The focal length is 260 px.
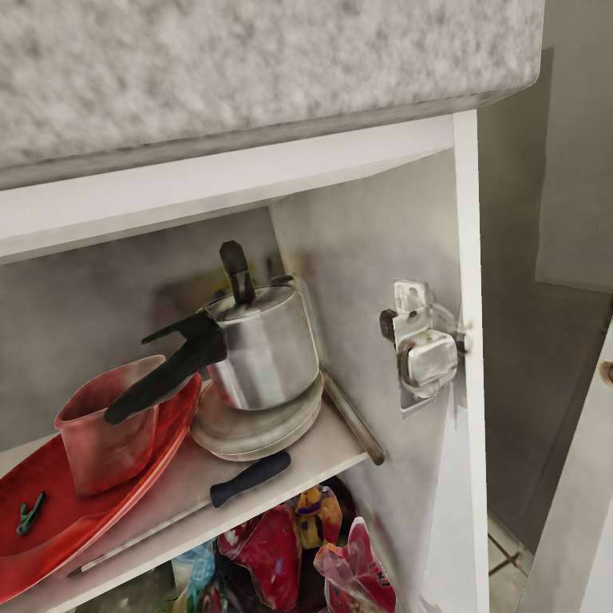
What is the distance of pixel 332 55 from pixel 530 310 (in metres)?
0.522

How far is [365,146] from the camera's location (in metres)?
0.100

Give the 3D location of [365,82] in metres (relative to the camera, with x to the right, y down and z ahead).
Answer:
(0.017, -0.066, 0.078)

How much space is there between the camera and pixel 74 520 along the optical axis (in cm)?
35.1

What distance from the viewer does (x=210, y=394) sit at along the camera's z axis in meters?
0.473

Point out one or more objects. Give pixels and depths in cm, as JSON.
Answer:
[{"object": "green clothes peg", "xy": [29, 517], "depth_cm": 35.7}, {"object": "cabinet hinge", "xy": [414, 330], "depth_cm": 13.0}, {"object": "dark handled screwdriver", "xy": [227, 490], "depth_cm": 32.7}, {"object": "red crumpled bag", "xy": [272, 575], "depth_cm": 48.5}, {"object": "silver pot", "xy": [241, 373], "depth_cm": 37.5}]

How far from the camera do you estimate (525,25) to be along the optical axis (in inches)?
3.47

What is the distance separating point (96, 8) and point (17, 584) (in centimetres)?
44.7

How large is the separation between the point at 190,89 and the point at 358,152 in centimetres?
6.0

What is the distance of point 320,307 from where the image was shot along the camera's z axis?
0.416 meters

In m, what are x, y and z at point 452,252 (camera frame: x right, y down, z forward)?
(0.071, -0.026, 0.128)

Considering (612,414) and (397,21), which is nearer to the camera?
(397,21)

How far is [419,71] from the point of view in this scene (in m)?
0.082

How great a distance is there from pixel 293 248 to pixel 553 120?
1.276ft

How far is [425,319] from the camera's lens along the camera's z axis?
13.1cm

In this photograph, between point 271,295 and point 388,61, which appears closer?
point 388,61

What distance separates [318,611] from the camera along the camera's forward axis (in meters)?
0.449

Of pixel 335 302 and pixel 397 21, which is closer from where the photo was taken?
pixel 397 21
